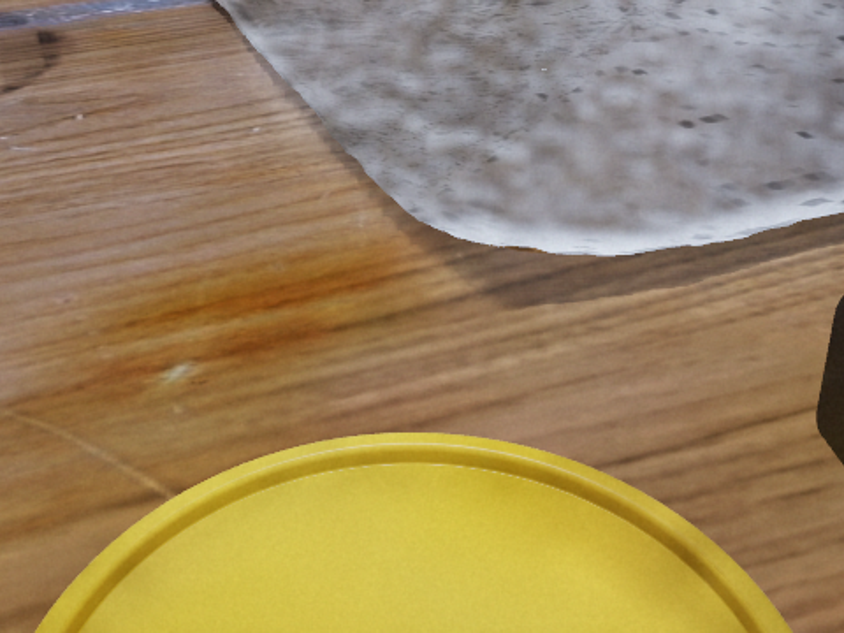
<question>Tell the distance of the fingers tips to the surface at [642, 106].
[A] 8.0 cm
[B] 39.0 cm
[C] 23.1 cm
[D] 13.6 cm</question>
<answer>[C]</answer>
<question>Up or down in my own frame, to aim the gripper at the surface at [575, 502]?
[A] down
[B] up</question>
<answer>[A]</answer>
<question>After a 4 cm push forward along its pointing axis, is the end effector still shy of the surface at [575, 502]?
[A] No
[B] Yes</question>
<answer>[A]</answer>
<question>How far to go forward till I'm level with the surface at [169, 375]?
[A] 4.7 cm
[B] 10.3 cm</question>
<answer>[B]</answer>
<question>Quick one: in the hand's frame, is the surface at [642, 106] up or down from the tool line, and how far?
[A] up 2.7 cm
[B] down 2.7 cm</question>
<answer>[B]</answer>
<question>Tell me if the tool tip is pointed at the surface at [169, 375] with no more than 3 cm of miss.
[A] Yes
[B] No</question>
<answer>[B]</answer>
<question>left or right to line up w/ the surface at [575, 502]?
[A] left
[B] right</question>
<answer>[B]</answer>
